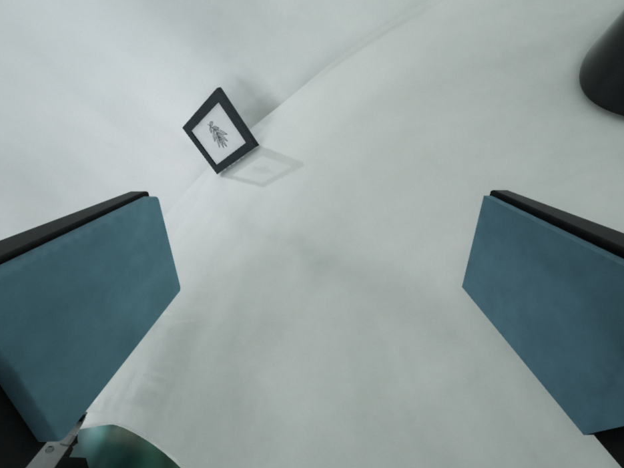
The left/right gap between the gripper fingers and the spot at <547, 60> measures 0.143m right.
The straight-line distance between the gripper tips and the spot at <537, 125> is 0.153m.
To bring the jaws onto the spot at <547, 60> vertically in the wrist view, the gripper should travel 0.064m up.
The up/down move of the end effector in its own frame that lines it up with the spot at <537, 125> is 0.027m up.
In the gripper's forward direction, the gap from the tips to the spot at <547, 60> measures 0.123m.
